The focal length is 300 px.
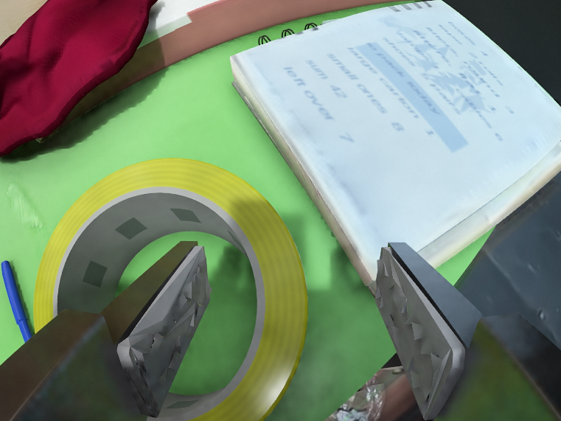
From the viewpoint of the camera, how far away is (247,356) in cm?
8.2

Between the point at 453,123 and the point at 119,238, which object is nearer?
the point at 119,238

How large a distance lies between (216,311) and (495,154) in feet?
0.543

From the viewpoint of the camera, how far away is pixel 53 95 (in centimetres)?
13.2

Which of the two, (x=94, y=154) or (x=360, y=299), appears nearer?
(x=360, y=299)

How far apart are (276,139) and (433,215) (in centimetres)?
8.5

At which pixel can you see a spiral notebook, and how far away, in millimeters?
[443, 110], 147 millimeters

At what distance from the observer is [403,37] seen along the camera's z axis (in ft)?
0.562

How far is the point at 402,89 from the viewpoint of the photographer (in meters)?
0.152

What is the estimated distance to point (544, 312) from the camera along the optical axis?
152 millimetres

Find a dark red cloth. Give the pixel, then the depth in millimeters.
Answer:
(23, 111), 134 millimeters

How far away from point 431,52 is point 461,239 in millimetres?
124

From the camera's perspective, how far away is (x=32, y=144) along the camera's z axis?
6.99 inches

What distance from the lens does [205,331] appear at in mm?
125

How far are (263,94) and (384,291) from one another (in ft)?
0.399

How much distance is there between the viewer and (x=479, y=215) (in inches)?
5.49

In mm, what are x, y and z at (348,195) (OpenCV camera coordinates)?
(29, -6, 127)

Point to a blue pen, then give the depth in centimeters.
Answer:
(23, 327), 11.8 centimeters

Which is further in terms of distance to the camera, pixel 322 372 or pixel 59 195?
pixel 59 195

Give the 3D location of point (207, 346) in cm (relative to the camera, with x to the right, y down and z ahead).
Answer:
(-3.3, 6.0, 12.3)

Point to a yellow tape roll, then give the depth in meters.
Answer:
[68,280], 0.098 meters
